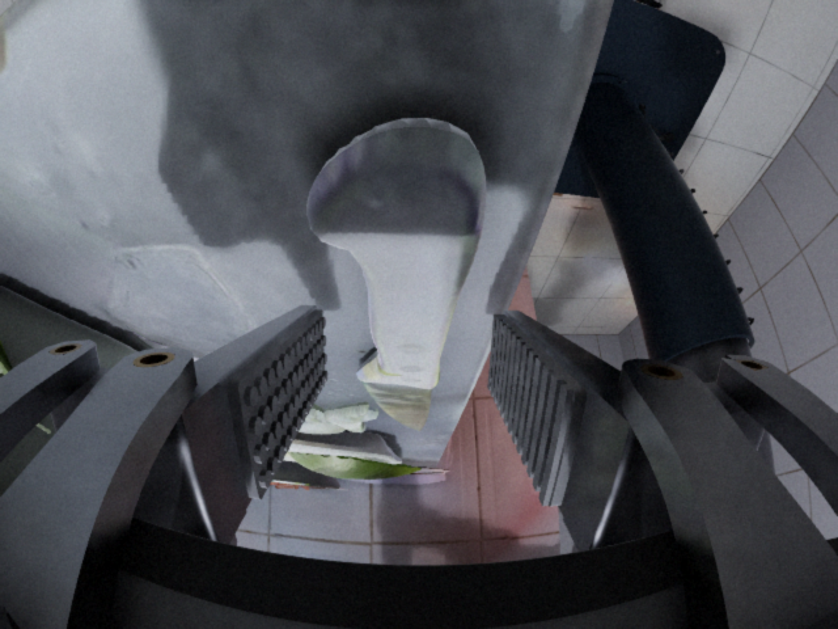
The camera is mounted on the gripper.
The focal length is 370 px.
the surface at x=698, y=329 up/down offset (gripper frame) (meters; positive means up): -0.059
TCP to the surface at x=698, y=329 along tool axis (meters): 0.232
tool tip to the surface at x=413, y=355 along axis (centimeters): 1.3
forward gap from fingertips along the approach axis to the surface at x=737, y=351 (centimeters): 20.1
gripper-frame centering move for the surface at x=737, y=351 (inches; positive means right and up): [14.8, -3.1]
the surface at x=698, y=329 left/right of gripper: right
